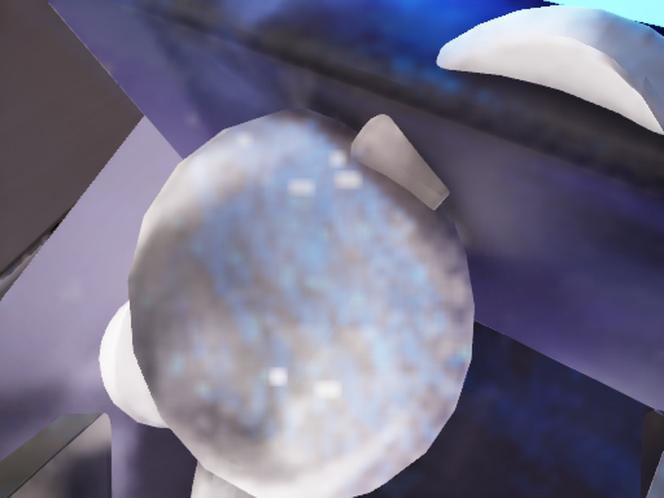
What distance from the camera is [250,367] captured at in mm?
91

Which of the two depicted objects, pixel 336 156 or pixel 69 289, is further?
pixel 69 289

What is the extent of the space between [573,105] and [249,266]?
44mm

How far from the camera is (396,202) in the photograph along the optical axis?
0.346 ft

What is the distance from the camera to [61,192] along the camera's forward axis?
22.4cm

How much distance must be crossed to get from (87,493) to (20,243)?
14.7cm

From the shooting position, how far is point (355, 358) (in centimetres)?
9.7

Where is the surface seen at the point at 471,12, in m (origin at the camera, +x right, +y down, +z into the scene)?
(0.018, -0.031, 0.092)

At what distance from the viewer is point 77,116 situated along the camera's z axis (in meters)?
0.217

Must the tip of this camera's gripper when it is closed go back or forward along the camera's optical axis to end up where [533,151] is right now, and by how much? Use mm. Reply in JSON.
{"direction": "back", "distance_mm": 27}

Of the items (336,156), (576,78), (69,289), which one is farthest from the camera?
(69,289)

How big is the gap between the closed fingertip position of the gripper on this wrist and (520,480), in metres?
0.052

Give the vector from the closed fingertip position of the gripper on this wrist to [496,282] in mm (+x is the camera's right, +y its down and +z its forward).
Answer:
(24, -28, 21)

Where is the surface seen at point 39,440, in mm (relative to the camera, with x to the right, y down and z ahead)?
(-36, 24, 88)

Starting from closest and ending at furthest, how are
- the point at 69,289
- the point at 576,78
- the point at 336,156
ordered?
the point at 576,78 < the point at 336,156 < the point at 69,289

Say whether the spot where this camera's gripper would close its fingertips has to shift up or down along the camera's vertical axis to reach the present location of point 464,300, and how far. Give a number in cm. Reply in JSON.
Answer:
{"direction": "up", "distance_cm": 2.6}

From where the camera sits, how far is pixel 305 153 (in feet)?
0.331

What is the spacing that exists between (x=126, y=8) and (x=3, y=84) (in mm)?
92

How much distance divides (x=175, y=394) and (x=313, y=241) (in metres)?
0.027

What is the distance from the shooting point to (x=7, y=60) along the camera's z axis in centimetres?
19.2

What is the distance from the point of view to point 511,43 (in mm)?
78

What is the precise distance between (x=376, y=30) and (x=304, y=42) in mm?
11

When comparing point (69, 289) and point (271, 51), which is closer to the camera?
point (271, 51)

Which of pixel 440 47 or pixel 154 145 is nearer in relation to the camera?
pixel 440 47

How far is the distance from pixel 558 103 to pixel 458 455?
9.5cm

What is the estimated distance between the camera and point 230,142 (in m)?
0.102

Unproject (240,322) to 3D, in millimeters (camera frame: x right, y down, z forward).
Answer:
(-12, 9, 91)
